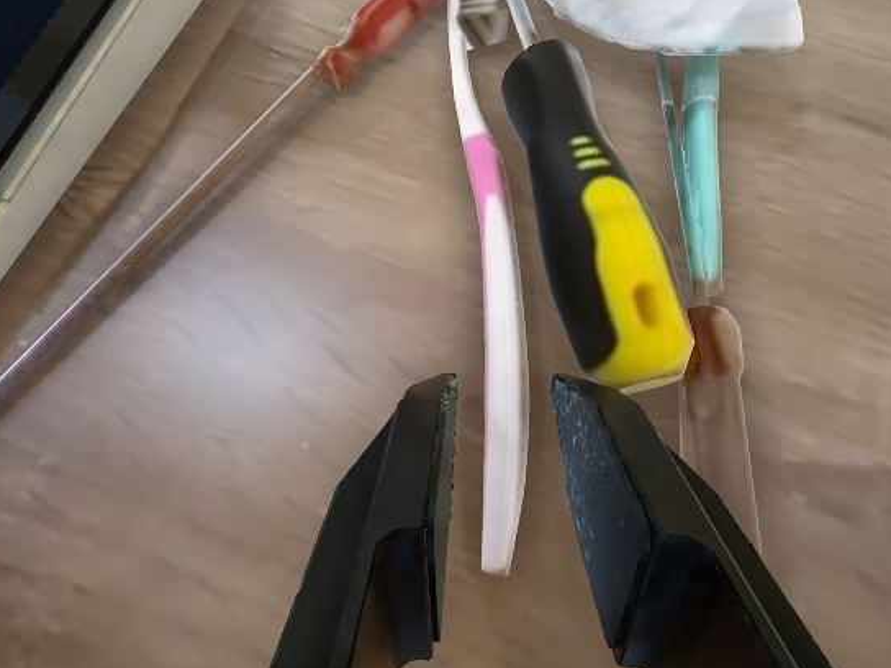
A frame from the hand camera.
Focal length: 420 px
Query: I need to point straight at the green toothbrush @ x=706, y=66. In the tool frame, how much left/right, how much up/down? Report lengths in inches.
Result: right 2.4 inches, up 2.8 inches
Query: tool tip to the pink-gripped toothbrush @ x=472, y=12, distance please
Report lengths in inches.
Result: 4.7 inches
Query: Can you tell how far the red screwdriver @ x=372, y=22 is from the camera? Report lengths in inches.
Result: 5.4 inches
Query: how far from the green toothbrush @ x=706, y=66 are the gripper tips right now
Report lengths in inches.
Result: 4.4 inches
